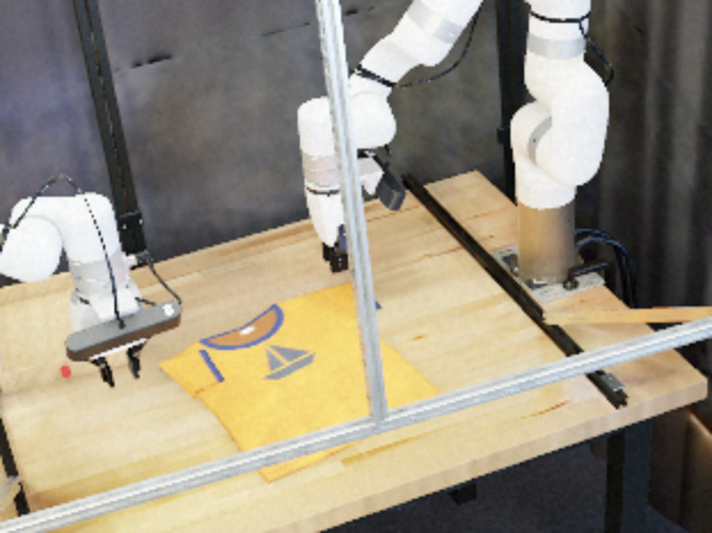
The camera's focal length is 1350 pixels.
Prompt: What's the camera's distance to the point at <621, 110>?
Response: About 2.70 m.

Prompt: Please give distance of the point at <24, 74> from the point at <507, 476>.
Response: The distance is about 1.46 m.

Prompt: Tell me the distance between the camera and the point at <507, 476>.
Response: Somewhere near 3.19 m.

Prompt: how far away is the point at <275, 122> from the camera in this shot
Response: About 2.76 m from the camera.

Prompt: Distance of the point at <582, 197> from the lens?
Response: It's 2.92 m away.

